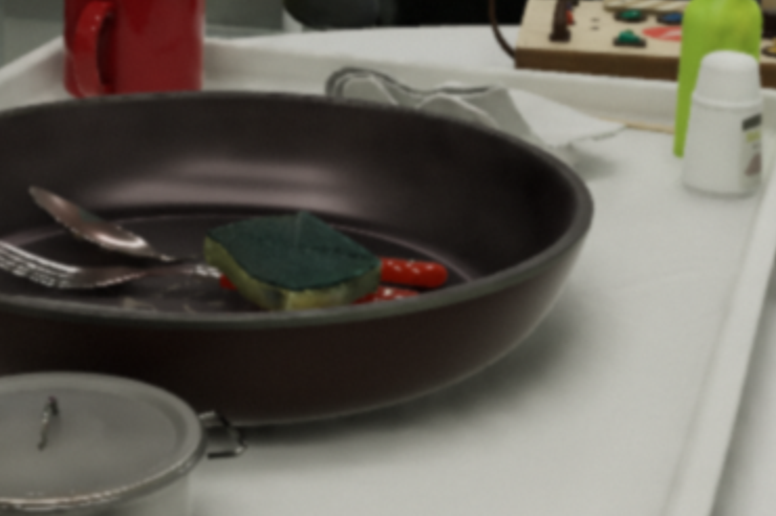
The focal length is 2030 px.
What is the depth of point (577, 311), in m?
0.88
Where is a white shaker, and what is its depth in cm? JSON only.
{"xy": [737, 118], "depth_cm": 103.6}
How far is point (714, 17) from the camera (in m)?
1.08
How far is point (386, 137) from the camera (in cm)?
98.3
